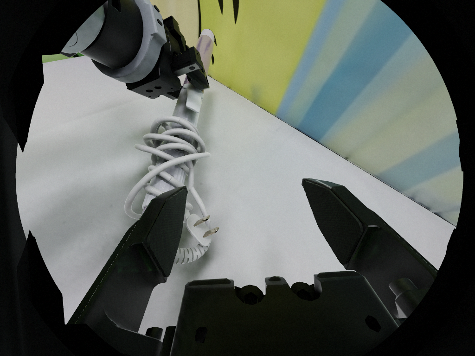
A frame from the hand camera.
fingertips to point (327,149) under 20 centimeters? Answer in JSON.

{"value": false}

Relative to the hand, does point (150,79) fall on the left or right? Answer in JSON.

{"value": "left"}

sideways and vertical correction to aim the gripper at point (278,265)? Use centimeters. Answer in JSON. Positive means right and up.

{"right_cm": 4.7, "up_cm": -13.9}

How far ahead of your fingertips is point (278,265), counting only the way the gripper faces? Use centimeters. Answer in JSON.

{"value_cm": 2.3}

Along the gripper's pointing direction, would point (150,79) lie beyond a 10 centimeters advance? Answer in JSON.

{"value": false}

